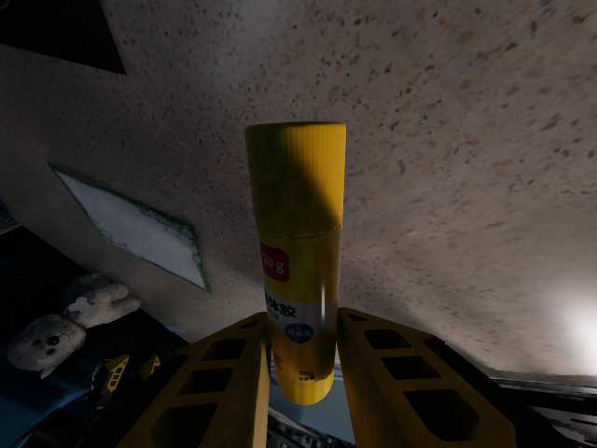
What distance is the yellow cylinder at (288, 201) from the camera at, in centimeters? Estimated at 4.5 cm.
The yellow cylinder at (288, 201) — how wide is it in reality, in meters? 0.023 m or so.
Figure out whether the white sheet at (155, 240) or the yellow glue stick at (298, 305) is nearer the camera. Pretty sure it's the yellow glue stick.
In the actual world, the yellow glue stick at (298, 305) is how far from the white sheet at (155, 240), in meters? Somewhere around 0.337 m.
